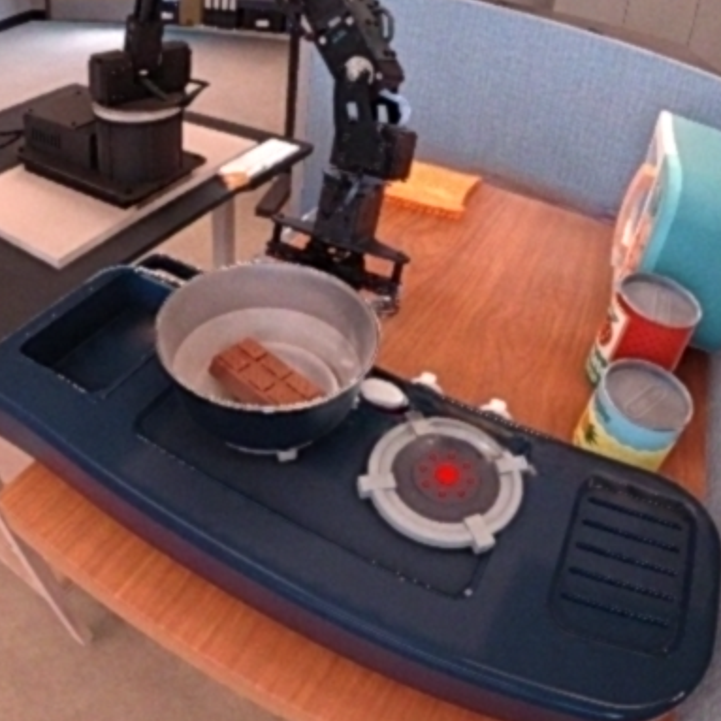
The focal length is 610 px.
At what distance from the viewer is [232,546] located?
273 millimetres

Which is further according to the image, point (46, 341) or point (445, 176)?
point (445, 176)

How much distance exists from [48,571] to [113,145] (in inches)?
22.61

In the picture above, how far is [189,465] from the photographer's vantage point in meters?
0.307

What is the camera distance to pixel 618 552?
0.954 feet

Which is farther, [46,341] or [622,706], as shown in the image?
[46,341]

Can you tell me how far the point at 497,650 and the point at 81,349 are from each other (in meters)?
0.324

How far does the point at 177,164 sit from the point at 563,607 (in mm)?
530

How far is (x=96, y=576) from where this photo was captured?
29.3cm

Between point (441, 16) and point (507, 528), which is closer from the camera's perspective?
point (507, 528)

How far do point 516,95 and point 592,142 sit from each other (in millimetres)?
113

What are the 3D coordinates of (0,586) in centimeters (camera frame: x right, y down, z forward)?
(-64.3, 43.7, 93.4)

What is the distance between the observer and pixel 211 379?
0.343m

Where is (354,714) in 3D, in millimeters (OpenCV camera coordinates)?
(-2, 170, 259)

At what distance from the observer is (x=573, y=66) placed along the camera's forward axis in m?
0.626

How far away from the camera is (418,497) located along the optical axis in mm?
305

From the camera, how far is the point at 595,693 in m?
0.230

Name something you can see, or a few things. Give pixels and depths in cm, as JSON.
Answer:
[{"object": "metal pot", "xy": [313, 341], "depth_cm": 37.1}, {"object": "dark blue toy stove", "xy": [590, 648], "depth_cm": 24.7}]
